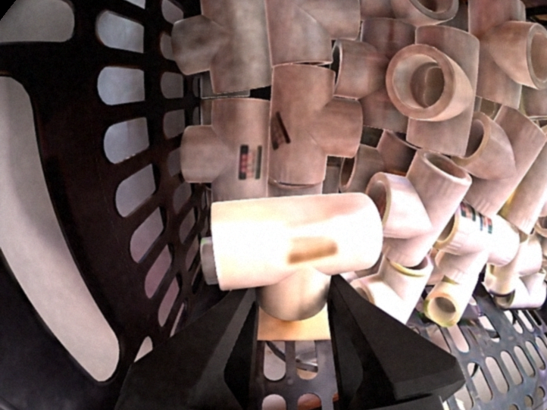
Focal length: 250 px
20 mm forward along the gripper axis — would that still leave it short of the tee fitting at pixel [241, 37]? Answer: Yes
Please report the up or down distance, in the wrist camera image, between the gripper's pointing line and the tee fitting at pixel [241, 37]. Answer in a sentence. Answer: Move 111 mm up.
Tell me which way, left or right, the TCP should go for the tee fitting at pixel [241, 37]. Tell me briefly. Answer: My answer: left.
